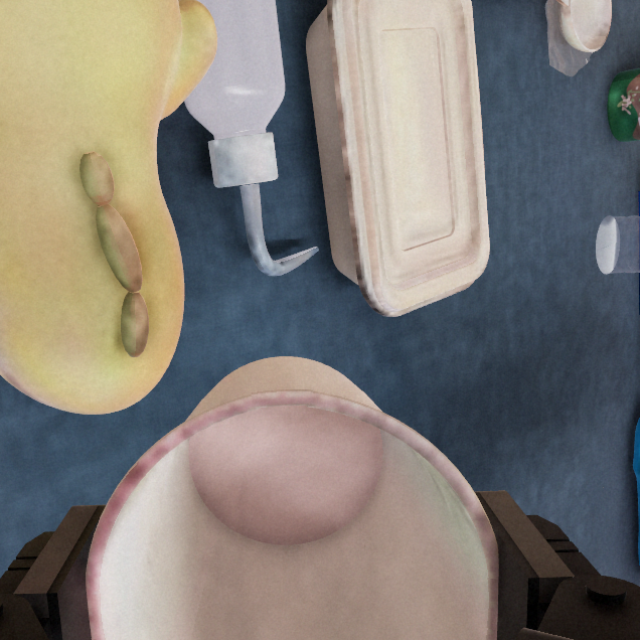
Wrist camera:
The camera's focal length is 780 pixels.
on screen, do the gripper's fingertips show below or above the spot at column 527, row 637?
above
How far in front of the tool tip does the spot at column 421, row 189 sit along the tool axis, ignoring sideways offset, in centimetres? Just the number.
32.6
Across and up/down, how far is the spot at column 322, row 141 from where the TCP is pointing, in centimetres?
right: 2.3 and up: 9.5
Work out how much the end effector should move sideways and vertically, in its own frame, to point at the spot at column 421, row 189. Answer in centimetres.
right: 8.1 and up: 6.9
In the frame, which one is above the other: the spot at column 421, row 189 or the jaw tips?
the spot at column 421, row 189
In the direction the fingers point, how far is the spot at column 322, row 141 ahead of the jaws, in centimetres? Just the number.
31.5
